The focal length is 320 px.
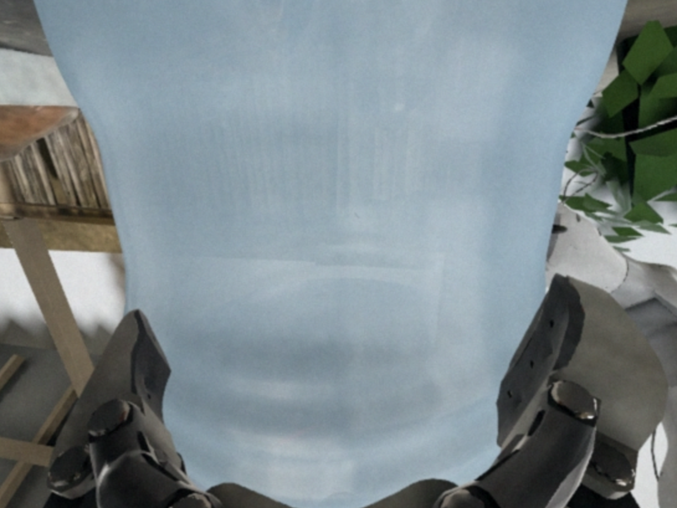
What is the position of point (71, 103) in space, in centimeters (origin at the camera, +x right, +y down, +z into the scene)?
(-78.9, -44.3, 98.3)

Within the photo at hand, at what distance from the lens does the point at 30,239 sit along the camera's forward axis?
1.30m

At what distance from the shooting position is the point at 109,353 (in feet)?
0.31

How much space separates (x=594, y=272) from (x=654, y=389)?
475 millimetres

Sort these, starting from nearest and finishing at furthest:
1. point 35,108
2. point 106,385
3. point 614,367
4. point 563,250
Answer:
point 614,367
point 106,385
point 563,250
point 35,108

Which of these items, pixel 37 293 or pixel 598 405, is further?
pixel 37 293

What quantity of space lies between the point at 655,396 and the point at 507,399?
0.167 feet

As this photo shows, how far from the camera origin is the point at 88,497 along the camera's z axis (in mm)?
71

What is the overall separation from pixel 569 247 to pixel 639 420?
1.430 feet

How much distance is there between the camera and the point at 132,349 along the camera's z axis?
9.5 cm

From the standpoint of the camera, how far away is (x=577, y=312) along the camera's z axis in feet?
0.24

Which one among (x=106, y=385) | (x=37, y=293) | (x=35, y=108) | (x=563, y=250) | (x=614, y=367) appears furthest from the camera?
(x=37, y=293)

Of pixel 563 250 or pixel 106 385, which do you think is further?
pixel 563 250

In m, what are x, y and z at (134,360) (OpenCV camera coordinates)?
(-0.057, 0.030, 0.092)

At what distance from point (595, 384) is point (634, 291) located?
55.0cm

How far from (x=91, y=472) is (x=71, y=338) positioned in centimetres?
183.7

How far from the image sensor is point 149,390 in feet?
0.32

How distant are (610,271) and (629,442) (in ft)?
1.63

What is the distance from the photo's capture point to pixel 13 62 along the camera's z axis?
836 mm

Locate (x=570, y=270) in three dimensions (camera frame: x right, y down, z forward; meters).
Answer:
(0.310, 0.023, 0.427)

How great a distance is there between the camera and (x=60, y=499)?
70 millimetres

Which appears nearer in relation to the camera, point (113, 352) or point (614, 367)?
point (614, 367)

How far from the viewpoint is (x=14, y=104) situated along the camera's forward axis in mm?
862
